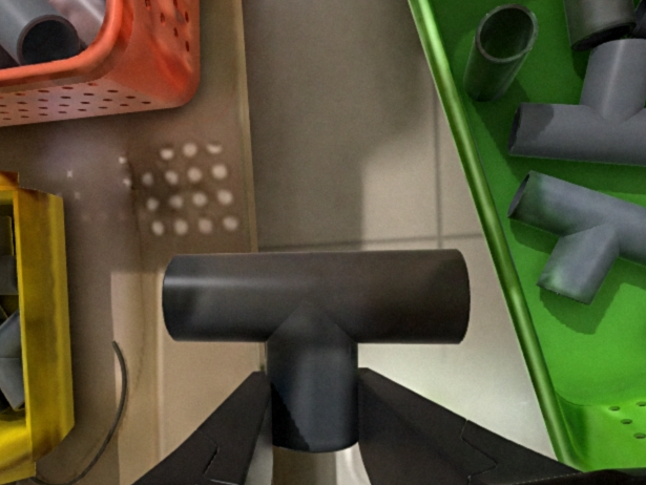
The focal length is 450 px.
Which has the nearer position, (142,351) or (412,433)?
(412,433)

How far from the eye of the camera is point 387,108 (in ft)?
0.877

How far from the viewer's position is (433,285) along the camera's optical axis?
9.5cm

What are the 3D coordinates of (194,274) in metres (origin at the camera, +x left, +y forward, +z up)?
(0.029, 0.098, -0.007)

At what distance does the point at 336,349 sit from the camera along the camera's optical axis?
0.312 feet

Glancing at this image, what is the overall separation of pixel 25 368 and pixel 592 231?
0.876ft

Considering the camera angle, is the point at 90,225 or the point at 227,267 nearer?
the point at 227,267

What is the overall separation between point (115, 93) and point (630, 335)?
267mm

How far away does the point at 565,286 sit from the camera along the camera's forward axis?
225 mm

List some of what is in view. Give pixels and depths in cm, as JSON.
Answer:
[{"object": "orange basket", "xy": [125, 44], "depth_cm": 14.4}, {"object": "tee", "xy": [296, 318], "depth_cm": 9.5}]

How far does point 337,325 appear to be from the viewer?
3.78 inches

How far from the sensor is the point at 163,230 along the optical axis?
0.224 m

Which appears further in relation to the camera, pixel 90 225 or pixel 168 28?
pixel 90 225

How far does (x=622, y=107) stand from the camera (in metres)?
0.222

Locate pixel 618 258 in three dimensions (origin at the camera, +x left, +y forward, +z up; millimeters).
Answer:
(-142, 243, -10)

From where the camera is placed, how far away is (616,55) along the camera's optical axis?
224mm

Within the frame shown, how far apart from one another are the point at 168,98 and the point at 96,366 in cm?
14.7

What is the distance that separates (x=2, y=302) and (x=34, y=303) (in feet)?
0.227
